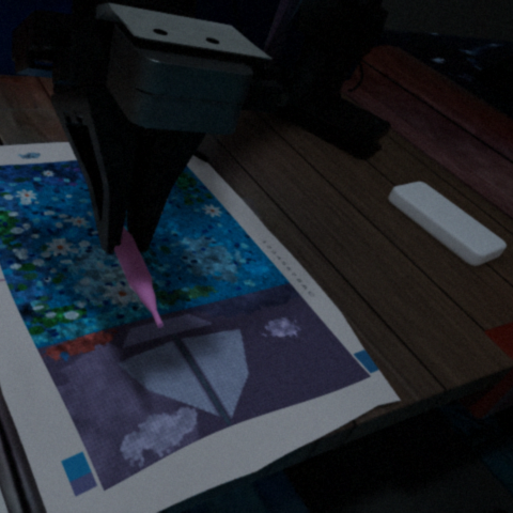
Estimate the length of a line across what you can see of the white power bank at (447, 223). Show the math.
Physical size: about 11.9 cm
Edge pixels: (397, 186), (494, 258)
Size in pixels = sqrt((494 - 397)^2 + (258 - 186)^2) = 121 px
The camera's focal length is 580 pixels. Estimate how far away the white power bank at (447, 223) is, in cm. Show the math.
Distance from the camera = focal length * physical size / size in pixels = 580 * 11.9 / 121 = 57.0 cm
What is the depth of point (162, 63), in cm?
18.2
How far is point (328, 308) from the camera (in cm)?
44.3
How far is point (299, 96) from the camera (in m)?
0.679
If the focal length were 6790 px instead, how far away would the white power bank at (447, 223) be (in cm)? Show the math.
Distance from the camera = focal length * physical size / size in pixels = 6790 * 11.9 / 121 = 667.8 cm
